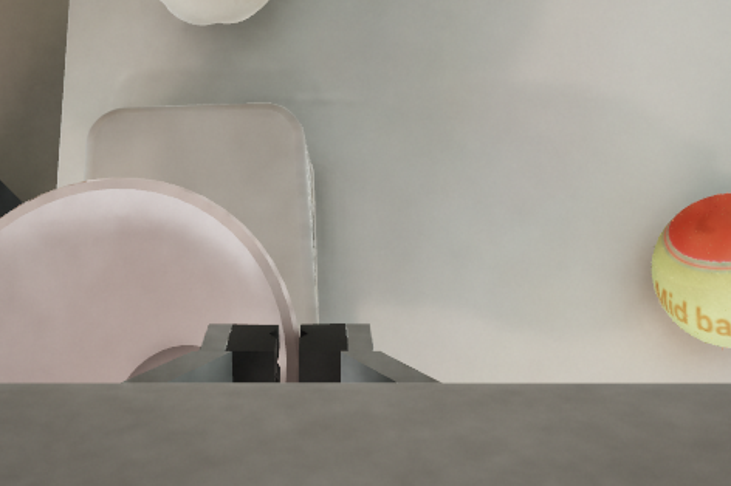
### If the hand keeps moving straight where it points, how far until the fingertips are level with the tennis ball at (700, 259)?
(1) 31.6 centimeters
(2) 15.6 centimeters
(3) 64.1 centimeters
2

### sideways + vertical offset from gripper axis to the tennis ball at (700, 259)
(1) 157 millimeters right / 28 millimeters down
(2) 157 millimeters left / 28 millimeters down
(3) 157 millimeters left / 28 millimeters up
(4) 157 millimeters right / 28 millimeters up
1

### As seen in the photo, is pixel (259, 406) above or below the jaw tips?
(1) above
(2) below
2

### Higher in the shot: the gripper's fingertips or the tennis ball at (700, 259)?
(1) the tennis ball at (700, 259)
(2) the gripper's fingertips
1

